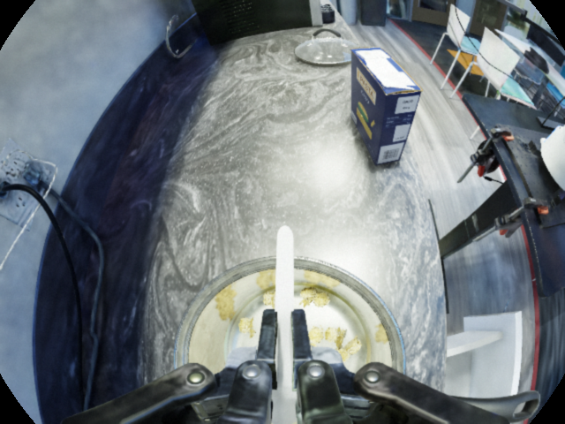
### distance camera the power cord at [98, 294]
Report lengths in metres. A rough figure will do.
The depth is 0.28 metres.

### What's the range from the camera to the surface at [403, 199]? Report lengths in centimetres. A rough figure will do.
The surface at [403, 199] sits about 27 centimetres away.

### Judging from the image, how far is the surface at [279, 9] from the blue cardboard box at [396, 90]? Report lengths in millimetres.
Around 604 millimetres, point to point.

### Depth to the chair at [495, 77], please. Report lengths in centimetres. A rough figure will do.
It's roughly 82 centimetres from the lens.

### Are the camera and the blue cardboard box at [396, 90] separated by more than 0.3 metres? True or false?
false

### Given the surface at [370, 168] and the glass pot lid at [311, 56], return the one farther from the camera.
The glass pot lid at [311, 56] is the more distant one.

